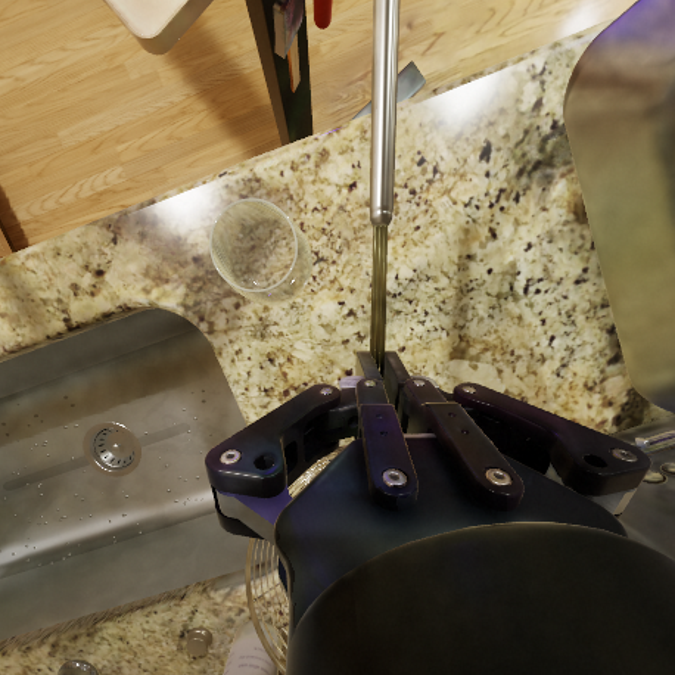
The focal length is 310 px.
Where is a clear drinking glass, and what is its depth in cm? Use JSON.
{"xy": [251, 246], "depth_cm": 32.9}
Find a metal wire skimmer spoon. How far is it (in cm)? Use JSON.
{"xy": [380, 165], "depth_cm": 14.4}
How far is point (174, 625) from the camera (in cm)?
43.4
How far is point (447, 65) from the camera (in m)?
1.074
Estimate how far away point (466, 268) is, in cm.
34.0
